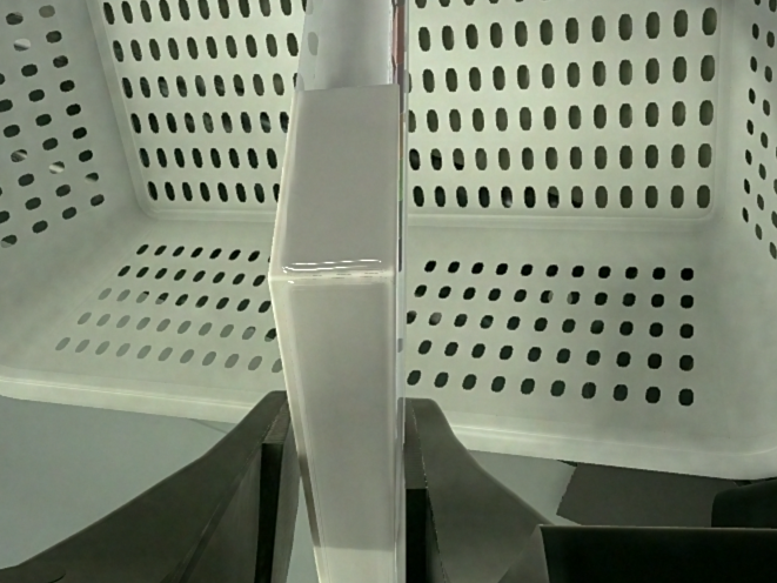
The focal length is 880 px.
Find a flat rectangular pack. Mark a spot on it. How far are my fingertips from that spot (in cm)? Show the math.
Where the fingertips would meet: pixel (359, 379), depth ≈ 14.2 cm
Flat rectangular pack: pixel (356, 466), depth ≈ 12.0 cm
Forward = object depth - fingertip depth = 12.0 - 14.2 = -2.2 cm
Right of the fingertips ≈ 0.1 cm
Down from the fingertips ≈ 1.0 cm
Total distance = √(forward² + right² + down²) = √((-2.2)² + 0.1² + 1.0²) = 2.4 cm
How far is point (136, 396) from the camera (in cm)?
33.4
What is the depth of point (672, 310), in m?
0.31
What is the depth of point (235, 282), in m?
0.43
